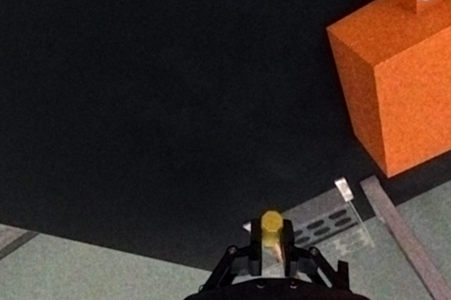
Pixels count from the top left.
axial distance tip to the clear test tube rack at (299, 212):
0.165 meters
the clear test tube rack at (299, 212) lateral displacement from the gripper axis:
right 0.053 meters
